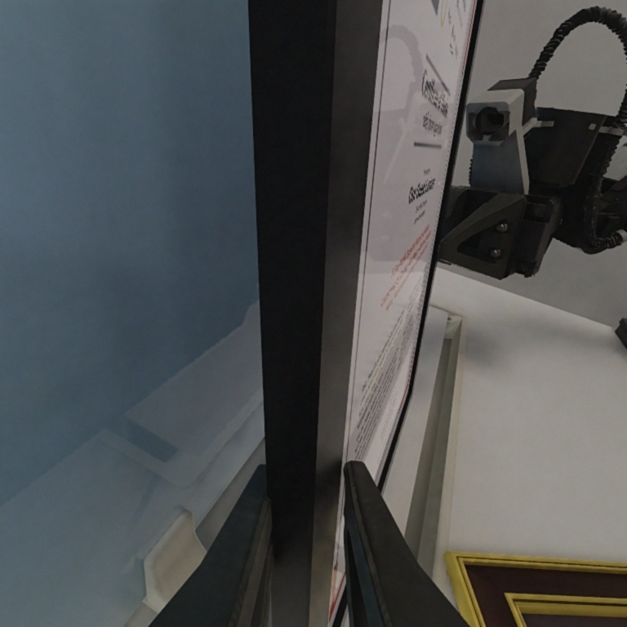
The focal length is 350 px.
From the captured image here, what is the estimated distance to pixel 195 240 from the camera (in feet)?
0.388

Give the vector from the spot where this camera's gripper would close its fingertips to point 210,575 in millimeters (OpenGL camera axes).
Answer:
(-16, 2, 39)

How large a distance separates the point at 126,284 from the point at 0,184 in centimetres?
3.8

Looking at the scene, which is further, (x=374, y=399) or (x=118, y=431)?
(x=374, y=399)

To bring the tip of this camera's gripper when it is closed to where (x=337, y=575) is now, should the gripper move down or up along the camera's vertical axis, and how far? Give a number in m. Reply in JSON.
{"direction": "down", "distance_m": 0.066}

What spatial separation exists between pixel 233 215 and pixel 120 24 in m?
0.066

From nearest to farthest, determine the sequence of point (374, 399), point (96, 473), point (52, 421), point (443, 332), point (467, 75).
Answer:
point (52, 421) < point (96, 473) < point (374, 399) < point (467, 75) < point (443, 332)

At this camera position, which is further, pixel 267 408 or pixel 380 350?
pixel 380 350

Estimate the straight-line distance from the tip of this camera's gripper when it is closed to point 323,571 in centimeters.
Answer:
2.8

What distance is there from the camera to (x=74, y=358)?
0.300 ft

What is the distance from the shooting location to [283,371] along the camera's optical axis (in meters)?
0.062

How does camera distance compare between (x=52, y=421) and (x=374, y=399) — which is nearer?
(x=52, y=421)

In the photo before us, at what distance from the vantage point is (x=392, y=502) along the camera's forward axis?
0.912 ft

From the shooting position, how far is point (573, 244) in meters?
0.360

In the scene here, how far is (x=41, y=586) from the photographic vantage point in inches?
4.43

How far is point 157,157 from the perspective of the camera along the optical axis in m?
0.092

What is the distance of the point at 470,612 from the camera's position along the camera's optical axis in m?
0.220

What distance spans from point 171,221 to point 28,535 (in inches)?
3.86

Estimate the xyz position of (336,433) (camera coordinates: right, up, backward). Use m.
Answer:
(0.005, -0.027, -0.080)

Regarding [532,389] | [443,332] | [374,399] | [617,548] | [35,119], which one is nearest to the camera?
[35,119]

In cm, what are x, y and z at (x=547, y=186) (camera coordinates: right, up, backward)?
(22.4, 12.2, -33.8)

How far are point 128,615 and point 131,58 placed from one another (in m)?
0.243

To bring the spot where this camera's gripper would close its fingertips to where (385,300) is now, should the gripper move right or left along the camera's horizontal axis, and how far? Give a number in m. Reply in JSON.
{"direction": "right", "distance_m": 0.026}

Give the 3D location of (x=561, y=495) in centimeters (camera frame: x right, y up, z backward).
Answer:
(22.8, -16.7, -32.4)

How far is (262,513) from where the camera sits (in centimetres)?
7.3

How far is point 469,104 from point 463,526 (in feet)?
1.066

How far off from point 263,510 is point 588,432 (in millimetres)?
479
